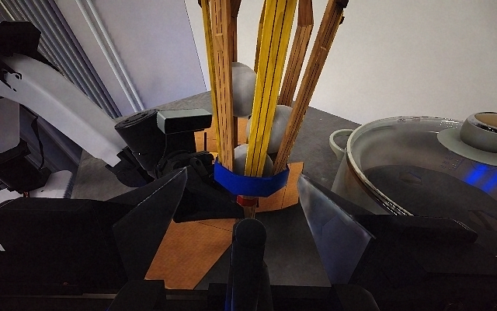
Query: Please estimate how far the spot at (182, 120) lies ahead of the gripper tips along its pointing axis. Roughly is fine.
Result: 10 cm.
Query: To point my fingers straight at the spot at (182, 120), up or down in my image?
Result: Up.
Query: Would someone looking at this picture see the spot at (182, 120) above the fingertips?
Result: Yes.
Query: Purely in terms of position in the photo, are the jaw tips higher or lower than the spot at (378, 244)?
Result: Higher.
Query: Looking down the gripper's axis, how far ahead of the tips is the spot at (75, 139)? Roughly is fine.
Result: 15 cm.
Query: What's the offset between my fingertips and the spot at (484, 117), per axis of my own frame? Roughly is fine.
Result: Right by 23 cm, up by 3 cm, forward by 5 cm.
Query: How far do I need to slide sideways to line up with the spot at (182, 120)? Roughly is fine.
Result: Left by 7 cm.
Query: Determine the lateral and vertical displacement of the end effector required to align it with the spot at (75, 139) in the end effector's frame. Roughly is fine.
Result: Left by 26 cm, down by 2 cm.
